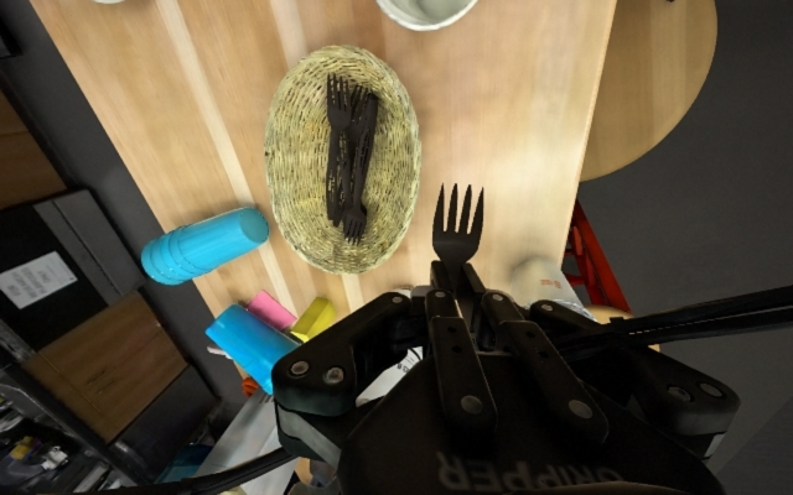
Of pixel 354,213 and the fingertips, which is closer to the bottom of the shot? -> the fingertips
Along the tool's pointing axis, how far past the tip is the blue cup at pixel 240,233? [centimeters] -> approximately 19.3 centimeters
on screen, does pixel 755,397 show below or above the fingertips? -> below
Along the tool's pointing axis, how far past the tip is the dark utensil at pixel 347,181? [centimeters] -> approximately 17.3 centimeters
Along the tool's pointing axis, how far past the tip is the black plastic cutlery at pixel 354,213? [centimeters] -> approximately 18.4 centimeters
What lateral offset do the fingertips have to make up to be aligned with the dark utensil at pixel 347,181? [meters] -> left: 0.087 meters
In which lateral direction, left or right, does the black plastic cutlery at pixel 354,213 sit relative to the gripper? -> left
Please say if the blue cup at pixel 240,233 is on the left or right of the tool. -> left
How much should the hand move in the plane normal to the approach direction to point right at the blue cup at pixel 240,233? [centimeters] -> left: 22.9 centimeters, down: 3.6 centimeters
